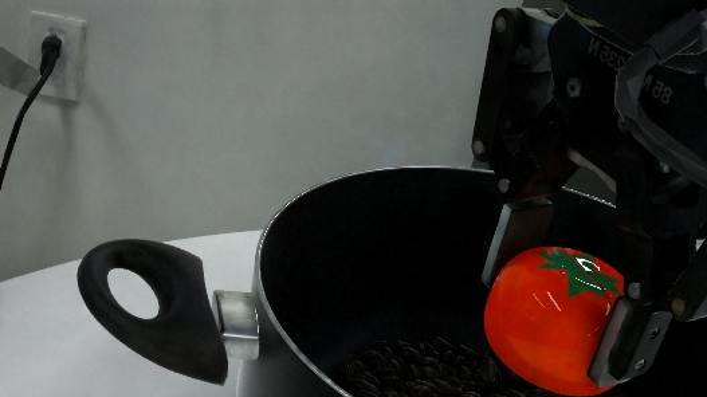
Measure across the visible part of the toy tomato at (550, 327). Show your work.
Real span ≈ 5.5 cm
Edge pixels: (545, 388), (559, 246)
Span in pixels = √((559 - 545)² + (388 - 246)²) = 143 px
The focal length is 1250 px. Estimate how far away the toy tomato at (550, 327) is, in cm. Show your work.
Depth = focal length × real span / span in pixels = 1250 × 5.5 / 143 = 48.1 cm
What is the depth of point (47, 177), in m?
1.65
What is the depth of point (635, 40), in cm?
30.0
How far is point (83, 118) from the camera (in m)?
1.61
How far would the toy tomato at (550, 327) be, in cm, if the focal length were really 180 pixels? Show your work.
Depth = focal length × real span / span in pixels = 180 × 5.5 / 143 = 6.9 cm
